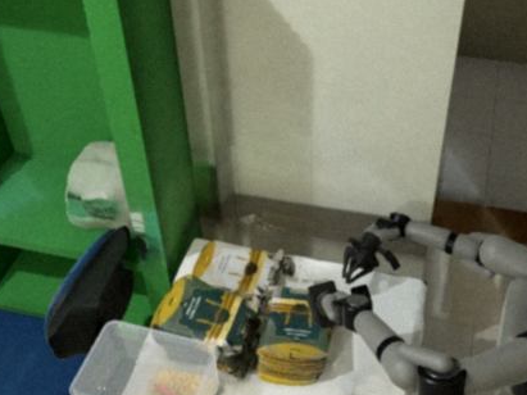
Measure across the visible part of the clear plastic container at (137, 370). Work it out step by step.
Physical size: about 30.0 cm
Endpoints: (85, 357), (205, 387)
Apparent size = sqrt((205 - 85)^2 + (387 - 357)^2) = 124 px
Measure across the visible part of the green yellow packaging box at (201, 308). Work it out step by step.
Physical size: about 22.1 cm
Endpoints: (166, 294), (245, 326)
Apparent size = sqrt((245 - 166)^2 + (326 - 294)^2) = 85 px
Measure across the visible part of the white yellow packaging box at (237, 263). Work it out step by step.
Physical size: about 22.5 cm
Endpoints: (201, 251), (275, 276)
Apparent size = sqrt((275 - 201)^2 + (276 - 251)^2) = 78 px
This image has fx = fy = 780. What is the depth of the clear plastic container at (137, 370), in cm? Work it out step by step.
Depth = focal length * physical size / apparent size = 780 * 30.0 / 124 = 188.7 cm
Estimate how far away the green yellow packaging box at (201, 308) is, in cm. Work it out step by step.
Depth = focal length * physical size / apparent size = 780 * 22.1 / 85 = 202.8 cm
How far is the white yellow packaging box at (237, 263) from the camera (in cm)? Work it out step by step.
Depth = focal length * physical size / apparent size = 780 * 22.5 / 78 = 225.0 cm
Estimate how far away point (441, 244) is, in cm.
213.5
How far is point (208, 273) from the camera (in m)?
2.156
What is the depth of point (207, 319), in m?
1.959
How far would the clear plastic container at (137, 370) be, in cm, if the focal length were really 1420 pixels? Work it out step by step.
Depth = focal length * physical size / apparent size = 1420 * 30.0 / 124 = 343.5 cm
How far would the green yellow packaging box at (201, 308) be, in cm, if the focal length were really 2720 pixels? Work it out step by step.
Depth = focal length * physical size / apparent size = 2720 * 22.1 / 85 = 707.2 cm
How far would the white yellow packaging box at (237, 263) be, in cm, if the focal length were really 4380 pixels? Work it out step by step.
Depth = focal length * physical size / apparent size = 4380 * 22.5 / 78 = 1263.5 cm
